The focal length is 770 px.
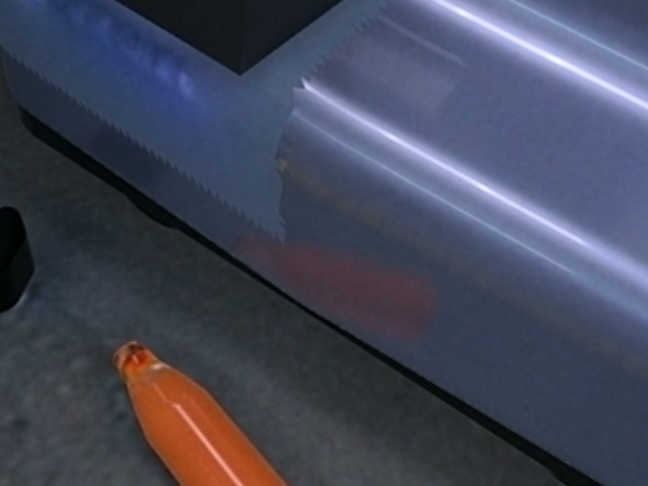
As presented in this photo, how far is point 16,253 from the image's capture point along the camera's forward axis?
682mm

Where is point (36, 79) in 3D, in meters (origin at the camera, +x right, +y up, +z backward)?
(-0.227, 0.130, -0.639)

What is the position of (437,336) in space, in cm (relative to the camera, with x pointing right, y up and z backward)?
(7.9, -6.5, -53.0)

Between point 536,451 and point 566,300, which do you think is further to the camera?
point 536,451

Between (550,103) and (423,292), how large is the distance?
155 millimetres

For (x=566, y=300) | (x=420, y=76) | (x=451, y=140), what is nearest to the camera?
(x=566, y=300)

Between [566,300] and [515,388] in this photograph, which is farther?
[515,388]

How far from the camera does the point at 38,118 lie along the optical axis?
68.8cm

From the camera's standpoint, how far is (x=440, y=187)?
1.520 ft

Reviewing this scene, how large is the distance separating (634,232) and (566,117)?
99 millimetres

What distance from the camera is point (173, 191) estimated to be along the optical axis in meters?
0.615

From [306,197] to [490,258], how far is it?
12.9 centimetres

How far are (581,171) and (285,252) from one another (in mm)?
218

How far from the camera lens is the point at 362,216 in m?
0.492

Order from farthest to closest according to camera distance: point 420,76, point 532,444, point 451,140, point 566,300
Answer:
point 532,444
point 420,76
point 451,140
point 566,300

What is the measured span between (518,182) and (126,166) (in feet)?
1.071

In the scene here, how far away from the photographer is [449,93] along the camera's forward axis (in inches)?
19.81

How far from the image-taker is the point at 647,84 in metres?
0.514

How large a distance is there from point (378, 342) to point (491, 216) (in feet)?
0.535

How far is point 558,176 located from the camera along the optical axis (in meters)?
0.470

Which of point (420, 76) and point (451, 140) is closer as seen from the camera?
point (451, 140)

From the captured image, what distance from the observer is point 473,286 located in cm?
47.6

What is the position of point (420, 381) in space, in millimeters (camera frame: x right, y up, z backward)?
(76, -109, -602)
